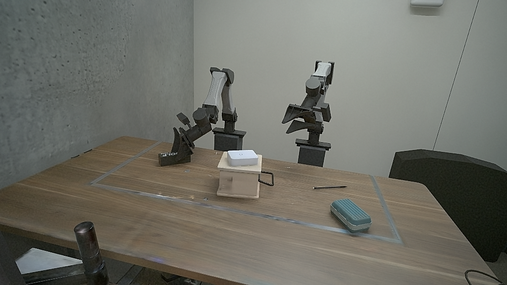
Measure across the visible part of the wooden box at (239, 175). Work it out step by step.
Real span ≈ 13.3 cm
Opposite edges: (219, 173), (258, 177)
Apparent span = √((258 - 219)² + (177 - 173)²) = 39 px
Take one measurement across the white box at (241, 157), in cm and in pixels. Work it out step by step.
Real span ≈ 11.2 cm
Opposite edges: (227, 158), (258, 157)
Apparent span = √((258 - 227)² + (158 - 157)²) = 31 px
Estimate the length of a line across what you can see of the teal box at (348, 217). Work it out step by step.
Real span ≈ 7.8 cm
Opposite edges: (342, 224), (359, 207)
Apparent span = √((359 - 342)² + (224 - 207)²) = 24 px
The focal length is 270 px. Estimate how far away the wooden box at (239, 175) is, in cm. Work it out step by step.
Distance from the camera = focal length · real span / apparent span = 270 · 13.3 / 39 = 92.1 cm
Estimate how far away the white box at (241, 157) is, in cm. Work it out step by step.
Distance from the camera = focal length · real span / apparent span = 270 · 11.2 / 31 = 97.5 cm
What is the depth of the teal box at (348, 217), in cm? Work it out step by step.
Distance from the camera = focal length · real span / apparent span = 270 · 7.8 / 24 = 87.8 cm
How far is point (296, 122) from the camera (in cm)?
115.0
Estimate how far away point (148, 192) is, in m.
0.930
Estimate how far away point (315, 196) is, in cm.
99.6
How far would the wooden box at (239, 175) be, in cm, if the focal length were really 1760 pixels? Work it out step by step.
Distance from the camera = focal length · real span / apparent span = 1760 · 13.3 / 39 = 600.2 cm
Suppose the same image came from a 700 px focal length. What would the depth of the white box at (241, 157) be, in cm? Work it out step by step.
Distance from the camera = focal length · real span / apparent span = 700 · 11.2 / 31 = 252.9 cm
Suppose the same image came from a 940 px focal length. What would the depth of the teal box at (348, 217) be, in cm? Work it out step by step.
Distance from the camera = focal length · real span / apparent span = 940 · 7.8 / 24 = 305.5 cm
